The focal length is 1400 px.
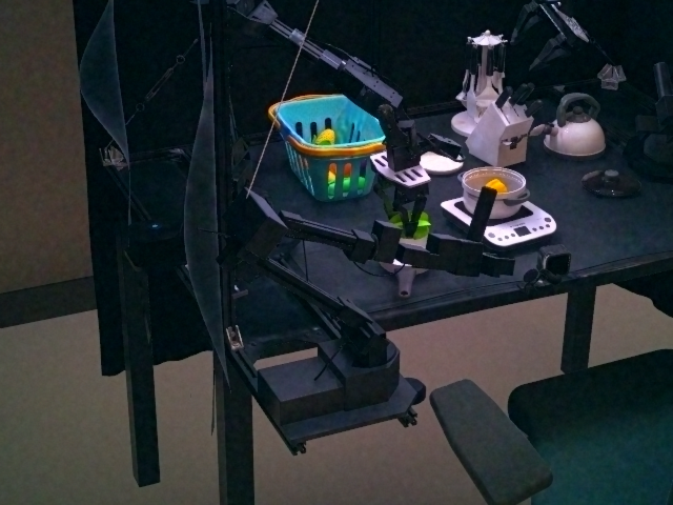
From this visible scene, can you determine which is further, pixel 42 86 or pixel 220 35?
pixel 42 86

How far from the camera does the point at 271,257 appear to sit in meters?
2.410

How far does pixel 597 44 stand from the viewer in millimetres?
3167

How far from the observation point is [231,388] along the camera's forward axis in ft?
7.619

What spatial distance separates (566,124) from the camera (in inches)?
111.53

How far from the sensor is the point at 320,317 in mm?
2241

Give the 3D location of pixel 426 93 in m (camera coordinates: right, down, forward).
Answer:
(0.195, -0.346, 3.035)

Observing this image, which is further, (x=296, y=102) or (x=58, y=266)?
(x=58, y=266)

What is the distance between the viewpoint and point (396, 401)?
2014 mm

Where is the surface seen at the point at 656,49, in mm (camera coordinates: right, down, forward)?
(702, -444, 3065)

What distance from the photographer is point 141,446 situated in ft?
10.030

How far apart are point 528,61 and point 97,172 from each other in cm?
99.4

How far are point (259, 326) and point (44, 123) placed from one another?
57.94 inches

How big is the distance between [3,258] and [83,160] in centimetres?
33.1

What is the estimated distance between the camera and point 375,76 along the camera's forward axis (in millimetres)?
2300

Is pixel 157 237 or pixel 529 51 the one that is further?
pixel 529 51

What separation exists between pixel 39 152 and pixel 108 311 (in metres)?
0.736

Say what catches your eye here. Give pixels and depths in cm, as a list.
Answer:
- pot lid (599, 183): 270.3 cm
- ladle (461, 98): 295.1 cm
- white knife block (502, 155): 277.5 cm
